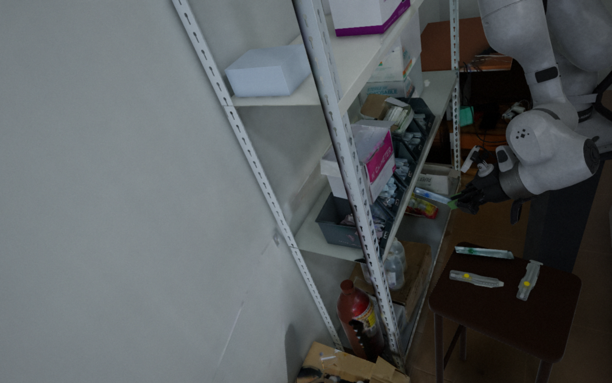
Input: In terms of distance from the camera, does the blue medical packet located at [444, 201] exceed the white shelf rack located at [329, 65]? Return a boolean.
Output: true
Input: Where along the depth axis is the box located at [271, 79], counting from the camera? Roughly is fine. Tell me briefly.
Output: The camera is 0.8m from the box located at [271, 79].
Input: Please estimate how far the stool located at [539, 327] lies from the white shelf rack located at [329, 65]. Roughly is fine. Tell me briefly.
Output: Around 0.7m, point to point.
